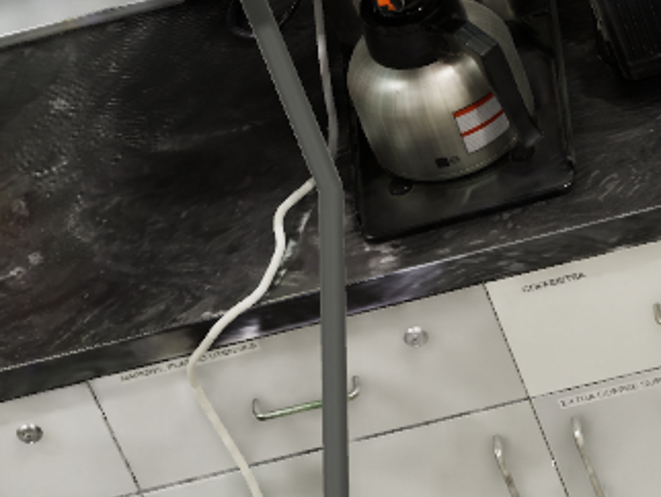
Input: Estimate the distance that separates pixel (641, 113) and the steel coffee carafe at (448, 81). [centimetres]
Output: 20
Input: Report the depth value at pixel (157, 339). [centimetres]
Output: 406
Input: Tell me the distance from the camera to pixel (113, 235). [centimetres]
Output: 418
Input: Estimate the real-world distance between pixel (113, 235) and pixel (157, 339). [centimetres]
Output: 16
Input: How far from the camera would you say pixel (109, 21) is? [centimetres]
Output: 444
Input: Need depth of pixel (569, 181) from the camera. [centimetres]
Output: 401
Input: What depth does the camera see the steel coffee carafe at (448, 81) at? [centimetres]
Output: 399
